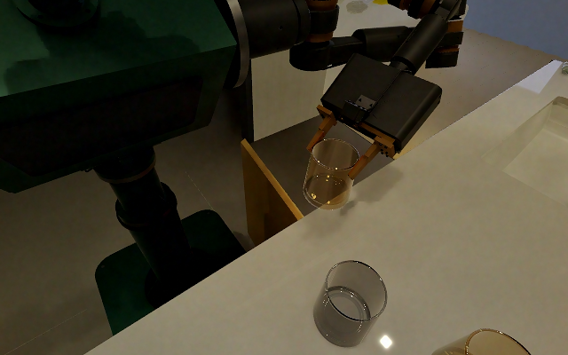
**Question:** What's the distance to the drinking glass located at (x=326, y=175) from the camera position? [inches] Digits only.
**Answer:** 15.7

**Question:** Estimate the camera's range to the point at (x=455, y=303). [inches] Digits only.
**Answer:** 15.9

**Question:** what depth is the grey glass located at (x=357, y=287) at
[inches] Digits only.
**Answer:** 15.2

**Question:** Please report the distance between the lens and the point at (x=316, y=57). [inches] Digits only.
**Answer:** 21.8

